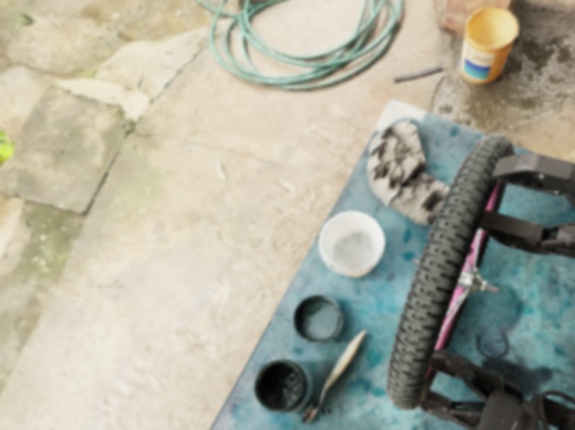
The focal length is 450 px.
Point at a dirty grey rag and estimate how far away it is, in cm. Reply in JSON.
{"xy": [398, 153], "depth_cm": 90.7}
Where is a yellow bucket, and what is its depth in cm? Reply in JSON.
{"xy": [487, 29], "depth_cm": 170.5}
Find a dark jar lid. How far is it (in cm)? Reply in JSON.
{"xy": [312, 327], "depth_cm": 84.5}
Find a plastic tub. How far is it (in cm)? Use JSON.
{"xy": [350, 256], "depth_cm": 88.0}
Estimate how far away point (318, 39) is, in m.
1.891
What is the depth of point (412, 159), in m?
0.892
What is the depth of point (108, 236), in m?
1.698
